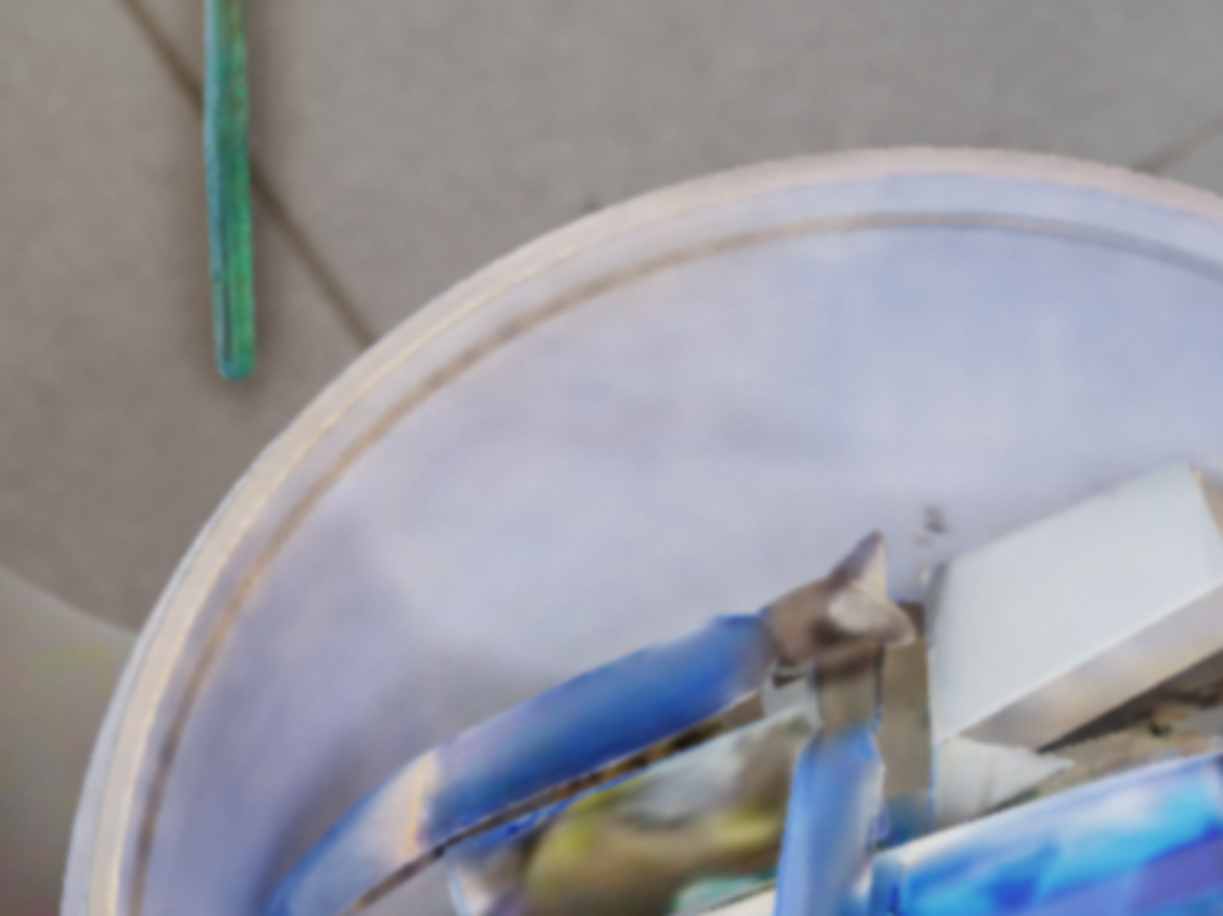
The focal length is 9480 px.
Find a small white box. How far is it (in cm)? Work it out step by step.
Pixel: (1084, 597)
Edge pixels: (1013, 532), (1110, 708)
Span in the image = √((1110 − 1013)² + (708 − 532)²) = 201 px
Physical span ≈ 2.7 cm
Distance from the camera = focal length × physical span / span in the image = 9480 × 2.7 / 201 = 127.3 cm
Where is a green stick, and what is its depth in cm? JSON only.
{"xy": [229, 135], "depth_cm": 140.4}
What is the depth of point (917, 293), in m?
1.220
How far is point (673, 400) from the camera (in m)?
1.239
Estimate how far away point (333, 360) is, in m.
1.398
